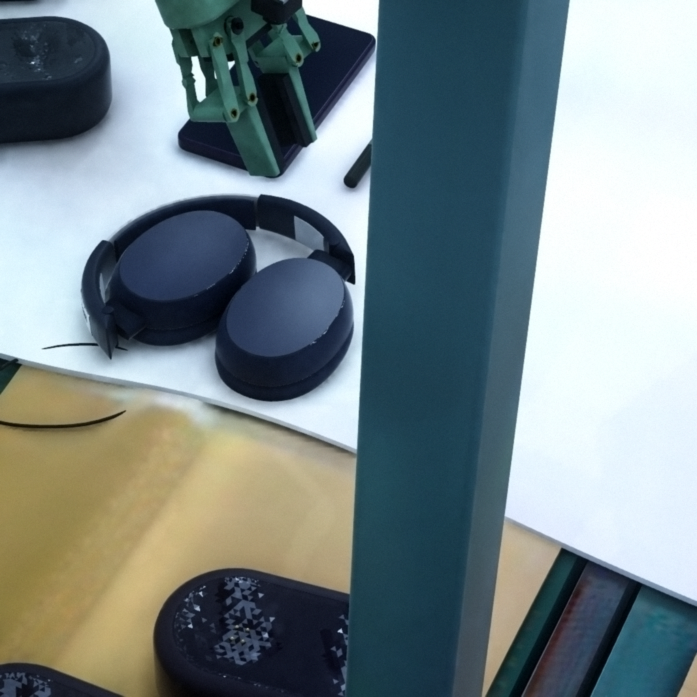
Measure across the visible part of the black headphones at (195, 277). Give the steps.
True size ~ 17.6 cm
Endpoints: (94, 249), (353, 322)
Size in pixels = sqrt((353 - 94)**2 + (322 - 249)**2) = 269 px
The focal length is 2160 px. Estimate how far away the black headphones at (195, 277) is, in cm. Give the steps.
Distance from the camera = focal length * true size / size in pixels = 2160 * 17.6 / 269 = 141.3 cm
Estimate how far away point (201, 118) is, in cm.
131.6
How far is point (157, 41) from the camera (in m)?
1.56
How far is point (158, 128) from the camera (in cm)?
149.3
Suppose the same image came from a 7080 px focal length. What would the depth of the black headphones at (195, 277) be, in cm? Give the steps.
Distance from the camera = focal length * true size / size in pixels = 7080 * 17.6 / 269 = 463.2 cm
